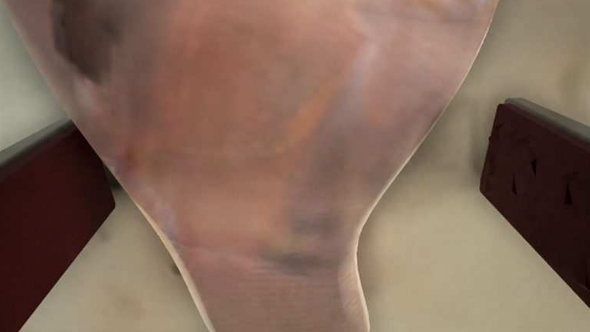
Input: The surface at (584,32) is how far from the camera in inches? Number only.
Output: 3.1
Input: depth from camera for the surface at (525,266)
[inches] Number only.
Output: 3.7
Input: the surface at (165,330) further from lens than the surface at (515,179)
Output: Yes
Input: Depth to the surface at (356,316), please. [inches] Number only.
Output: 2.9
Input: Work out how far the surface at (481,260) is from the camera's viewpoint. [inches] Number only.
Output: 3.7
